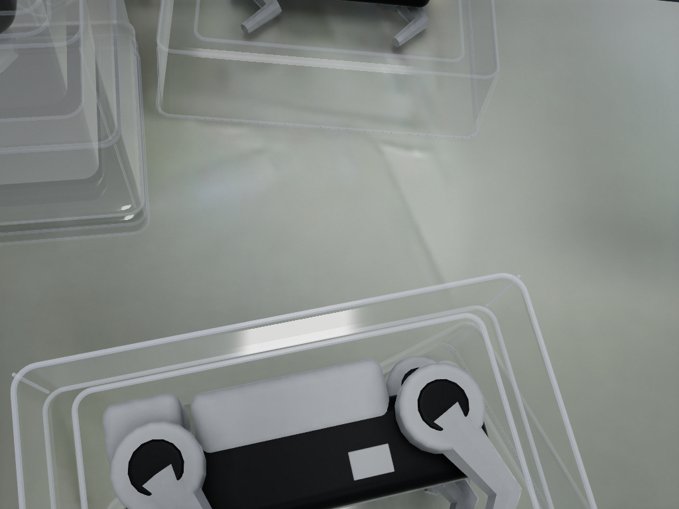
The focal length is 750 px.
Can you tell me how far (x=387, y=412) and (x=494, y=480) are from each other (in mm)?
36

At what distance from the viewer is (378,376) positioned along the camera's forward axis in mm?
225

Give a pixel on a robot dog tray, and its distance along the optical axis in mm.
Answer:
[335,95], 364 mm

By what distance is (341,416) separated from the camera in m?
0.220

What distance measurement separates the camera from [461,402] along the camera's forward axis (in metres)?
0.212

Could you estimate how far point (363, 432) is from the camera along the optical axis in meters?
0.219

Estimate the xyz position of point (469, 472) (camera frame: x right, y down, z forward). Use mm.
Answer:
(36, 61, 210)

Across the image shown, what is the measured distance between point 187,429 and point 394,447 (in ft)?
0.212

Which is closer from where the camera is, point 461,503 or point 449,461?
point 449,461

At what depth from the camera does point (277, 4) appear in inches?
15.64

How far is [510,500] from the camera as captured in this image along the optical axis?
0.205 m

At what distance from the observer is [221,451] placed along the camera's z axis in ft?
0.703

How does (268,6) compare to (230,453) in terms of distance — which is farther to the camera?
(268,6)

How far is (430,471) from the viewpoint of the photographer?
0.712 feet

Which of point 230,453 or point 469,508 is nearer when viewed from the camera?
point 230,453

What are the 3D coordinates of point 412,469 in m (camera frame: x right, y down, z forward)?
(0.021, 0.062, 0.216)

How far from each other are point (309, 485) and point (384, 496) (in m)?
0.022
